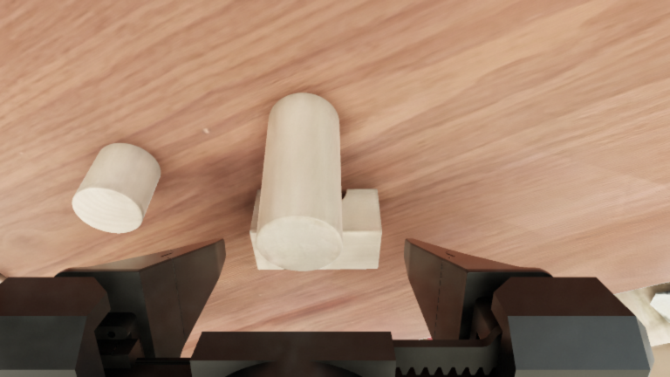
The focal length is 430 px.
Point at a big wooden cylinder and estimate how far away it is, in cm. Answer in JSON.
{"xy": [307, 206], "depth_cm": 14.6}
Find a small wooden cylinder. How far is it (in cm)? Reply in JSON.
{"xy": [102, 207], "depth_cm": 18.3}
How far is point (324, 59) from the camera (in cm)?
16.9
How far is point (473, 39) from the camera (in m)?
0.164
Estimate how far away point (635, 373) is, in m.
0.107
